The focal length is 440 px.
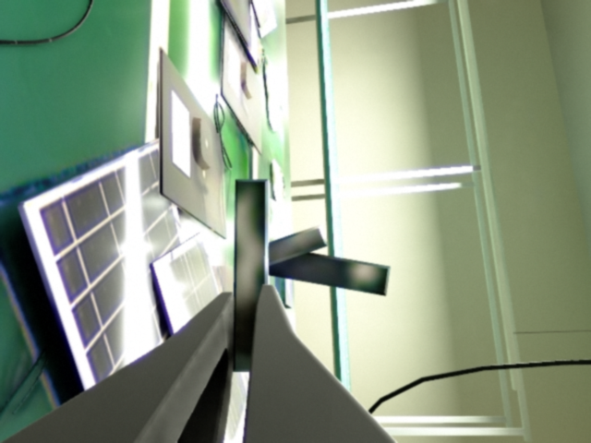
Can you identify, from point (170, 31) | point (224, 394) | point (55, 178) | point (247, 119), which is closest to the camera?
point (224, 394)

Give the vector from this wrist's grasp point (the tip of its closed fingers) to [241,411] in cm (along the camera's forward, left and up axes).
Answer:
(42.9, 5.4, -21.1)

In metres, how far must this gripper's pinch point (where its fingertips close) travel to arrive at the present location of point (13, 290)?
0.214

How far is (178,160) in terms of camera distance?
1.623ft

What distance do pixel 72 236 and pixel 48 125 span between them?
0.082m

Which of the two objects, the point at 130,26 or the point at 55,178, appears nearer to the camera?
the point at 55,178

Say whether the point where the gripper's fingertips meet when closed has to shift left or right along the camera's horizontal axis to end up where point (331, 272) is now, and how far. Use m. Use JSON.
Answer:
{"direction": "right", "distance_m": 0.022}

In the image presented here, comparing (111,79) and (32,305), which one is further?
(111,79)

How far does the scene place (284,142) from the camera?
1300 mm

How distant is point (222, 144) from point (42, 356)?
0.445m

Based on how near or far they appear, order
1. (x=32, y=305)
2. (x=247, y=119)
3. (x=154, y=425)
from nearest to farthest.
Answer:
(x=154, y=425)
(x=32, y=305)
(x=247, y=119)

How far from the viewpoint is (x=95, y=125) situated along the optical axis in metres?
0.358

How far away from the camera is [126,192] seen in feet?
1.216

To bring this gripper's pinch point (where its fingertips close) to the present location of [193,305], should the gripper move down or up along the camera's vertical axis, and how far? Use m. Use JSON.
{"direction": "down", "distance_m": 0.067}

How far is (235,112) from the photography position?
0.776 m

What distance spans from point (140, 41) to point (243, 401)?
1.427 ft

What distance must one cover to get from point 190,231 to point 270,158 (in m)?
0.538

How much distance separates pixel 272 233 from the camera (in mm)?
955

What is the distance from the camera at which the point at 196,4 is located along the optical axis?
0.637 meters

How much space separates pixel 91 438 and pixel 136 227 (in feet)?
1.144

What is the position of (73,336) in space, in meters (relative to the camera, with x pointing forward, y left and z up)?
(0.275, 0.138, -0.072)

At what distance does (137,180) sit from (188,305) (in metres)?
0.144

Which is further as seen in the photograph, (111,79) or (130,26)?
(130,26)

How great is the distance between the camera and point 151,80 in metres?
0.463

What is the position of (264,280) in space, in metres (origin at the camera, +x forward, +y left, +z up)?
(0.115, 0.008, -0.015)

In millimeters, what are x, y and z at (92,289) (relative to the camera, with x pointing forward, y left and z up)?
(303, 139, -46)

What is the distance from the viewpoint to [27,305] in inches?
10.75
